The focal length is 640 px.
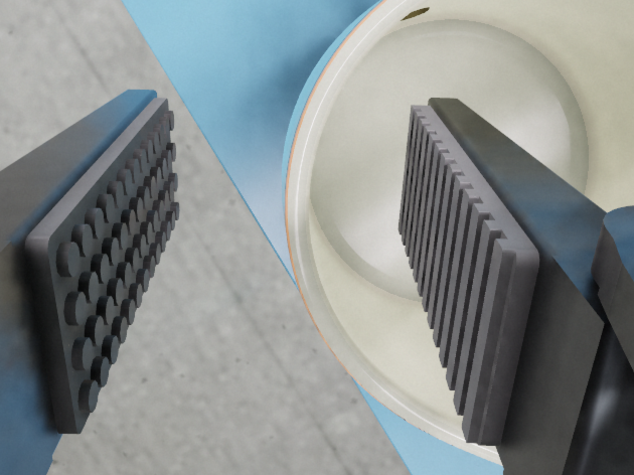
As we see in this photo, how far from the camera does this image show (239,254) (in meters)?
1.104

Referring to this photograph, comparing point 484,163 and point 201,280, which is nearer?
point 484,163

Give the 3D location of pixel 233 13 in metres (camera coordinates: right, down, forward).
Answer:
(-0.027, -0.074, 0.212)

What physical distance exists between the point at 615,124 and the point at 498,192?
0.454ft

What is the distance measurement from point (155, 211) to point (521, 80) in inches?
6.04

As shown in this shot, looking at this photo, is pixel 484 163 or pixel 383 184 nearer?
pixel 484 163

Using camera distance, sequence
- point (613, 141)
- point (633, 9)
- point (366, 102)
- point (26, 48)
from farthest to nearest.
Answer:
point (26, 48) → point (366, 102) → point (613, 141) → point (633, 9)

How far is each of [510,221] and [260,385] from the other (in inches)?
44.34

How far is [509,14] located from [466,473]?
0.160 meters

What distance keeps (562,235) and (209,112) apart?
177mm

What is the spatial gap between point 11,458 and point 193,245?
1.070 metres

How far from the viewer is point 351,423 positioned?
115.3 cm

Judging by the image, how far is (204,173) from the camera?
1081 millimetres

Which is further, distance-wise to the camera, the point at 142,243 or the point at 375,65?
the point at 375,65

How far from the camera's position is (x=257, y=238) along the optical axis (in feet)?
3.602

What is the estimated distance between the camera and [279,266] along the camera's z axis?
3.627ft

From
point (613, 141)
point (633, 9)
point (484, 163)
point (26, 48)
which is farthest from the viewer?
point (26, 48)

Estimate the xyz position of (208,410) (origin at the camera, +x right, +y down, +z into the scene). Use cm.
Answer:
(-19.8, 31.6, 116.0)

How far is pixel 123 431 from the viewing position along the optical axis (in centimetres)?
117.5

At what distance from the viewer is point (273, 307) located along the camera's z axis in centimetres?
112.0

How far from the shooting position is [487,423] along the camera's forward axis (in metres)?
0.062

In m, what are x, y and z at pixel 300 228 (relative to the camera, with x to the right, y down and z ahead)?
(-0.003, -0.001, 0.109)

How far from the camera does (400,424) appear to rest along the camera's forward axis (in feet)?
0.774
